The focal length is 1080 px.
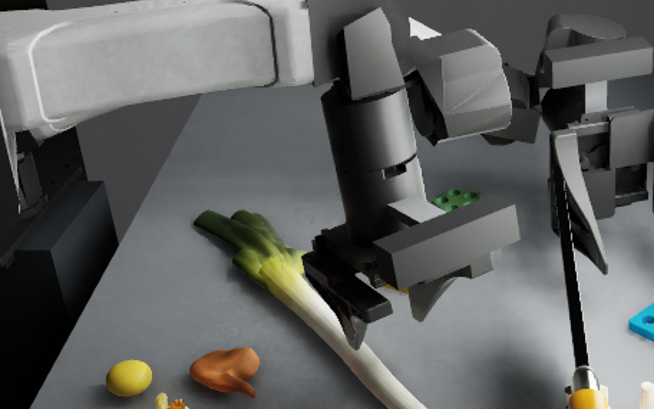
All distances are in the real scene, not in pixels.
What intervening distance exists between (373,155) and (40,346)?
0.59 metres

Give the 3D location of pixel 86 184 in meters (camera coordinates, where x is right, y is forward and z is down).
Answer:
(-0.258, 1.219, -0.023)

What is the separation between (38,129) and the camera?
3.546ft

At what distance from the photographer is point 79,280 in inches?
45.90

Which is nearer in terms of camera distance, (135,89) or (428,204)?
(135,89)

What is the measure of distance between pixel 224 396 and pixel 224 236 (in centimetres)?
22.6

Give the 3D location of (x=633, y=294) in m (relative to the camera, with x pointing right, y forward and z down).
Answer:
(0.263, 0.912, 0.078)

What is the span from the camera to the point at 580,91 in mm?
990

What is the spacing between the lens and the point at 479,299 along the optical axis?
0.94 metres

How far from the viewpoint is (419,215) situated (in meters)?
0.69

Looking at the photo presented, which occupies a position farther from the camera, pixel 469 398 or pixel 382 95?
pixel 469 398

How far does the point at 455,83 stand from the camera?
2.331 ft

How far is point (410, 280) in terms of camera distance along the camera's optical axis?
2.159 feet

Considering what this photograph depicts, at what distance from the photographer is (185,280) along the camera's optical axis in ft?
3.35

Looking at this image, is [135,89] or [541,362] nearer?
[135,89]

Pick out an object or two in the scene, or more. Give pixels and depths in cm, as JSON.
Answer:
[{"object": "long vegetable", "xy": [281, 261], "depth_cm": 97.5}]

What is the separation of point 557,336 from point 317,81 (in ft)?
1.11

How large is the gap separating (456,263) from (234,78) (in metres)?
0.18
